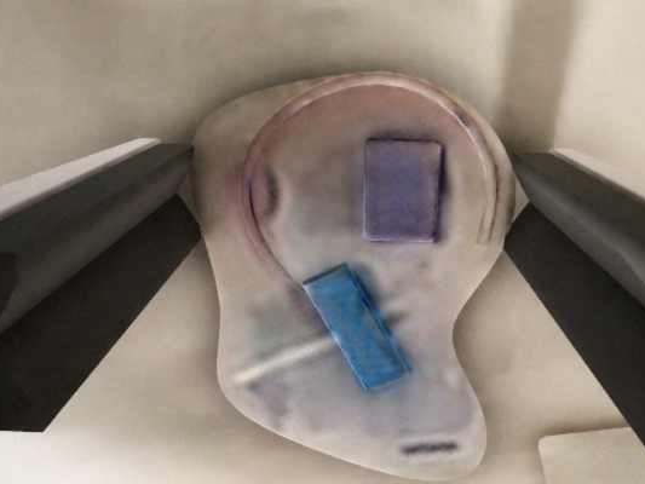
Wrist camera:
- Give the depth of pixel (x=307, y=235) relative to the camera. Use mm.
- 121 mm.
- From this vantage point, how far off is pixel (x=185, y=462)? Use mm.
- 165 mm.
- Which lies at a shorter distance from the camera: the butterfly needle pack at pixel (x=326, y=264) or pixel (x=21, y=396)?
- Pixel (x=21, y=396).
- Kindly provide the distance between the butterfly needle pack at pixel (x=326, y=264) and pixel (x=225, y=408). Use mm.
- 59 mm.
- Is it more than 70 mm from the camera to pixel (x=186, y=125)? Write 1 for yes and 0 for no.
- 1
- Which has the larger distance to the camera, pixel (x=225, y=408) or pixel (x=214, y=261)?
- Pixel (x=225, y=408).
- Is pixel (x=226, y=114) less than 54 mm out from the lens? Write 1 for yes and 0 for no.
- 0
